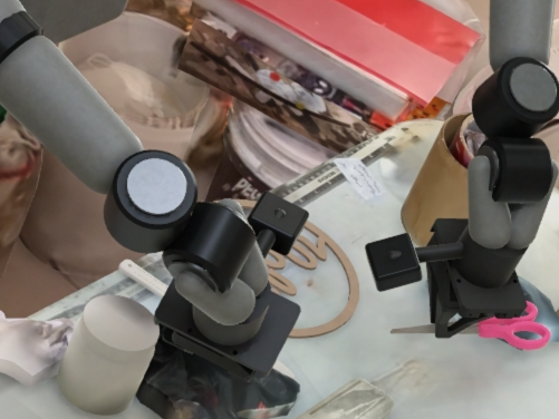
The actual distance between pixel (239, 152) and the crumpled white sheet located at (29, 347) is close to 140 cm.
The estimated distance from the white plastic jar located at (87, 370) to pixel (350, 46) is 140 cm.
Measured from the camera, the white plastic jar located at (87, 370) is 230 cm away.
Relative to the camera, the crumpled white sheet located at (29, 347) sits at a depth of 233 cm.
